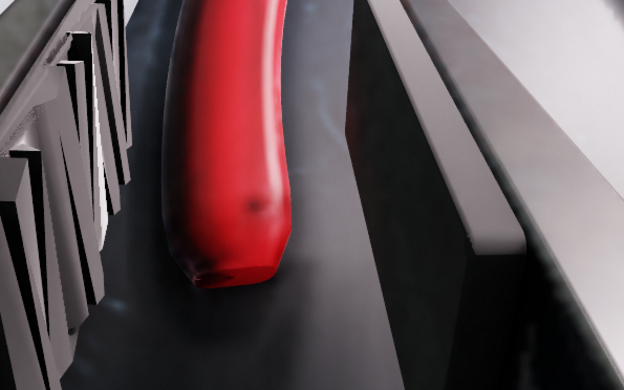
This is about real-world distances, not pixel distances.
- d(point (275, 135), point (207, 169)): 0.01 meters
- d(point (377, 252), point (274, 103)): 0.04 meters
- d(point (205, 183), point (443, 33)): 0.04 meters
- depth of point (443, 33): 0.06 meters
